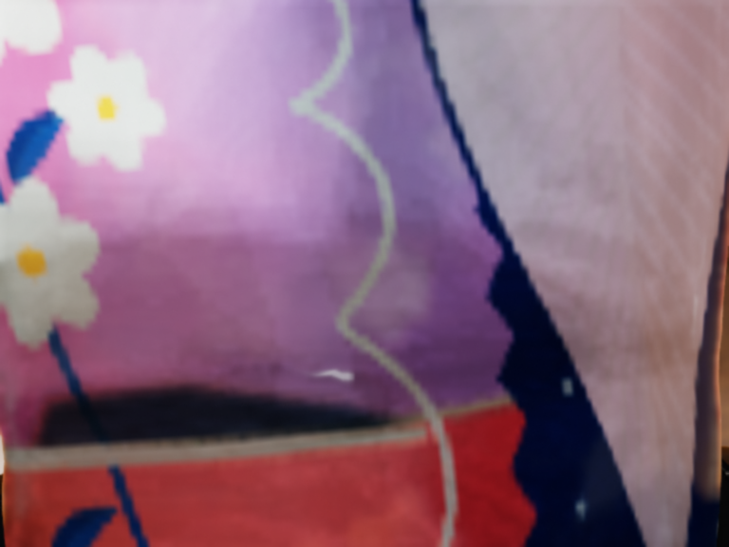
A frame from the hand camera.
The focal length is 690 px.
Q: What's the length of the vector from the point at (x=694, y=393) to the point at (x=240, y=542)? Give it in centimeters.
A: They're about 3.7 centimeters apart.
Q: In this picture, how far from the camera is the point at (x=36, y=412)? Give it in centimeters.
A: Depth: 5.6 centimeters.
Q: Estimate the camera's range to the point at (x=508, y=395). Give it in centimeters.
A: The point at (x=508, y=395) sits about 5.2 centimeters away.
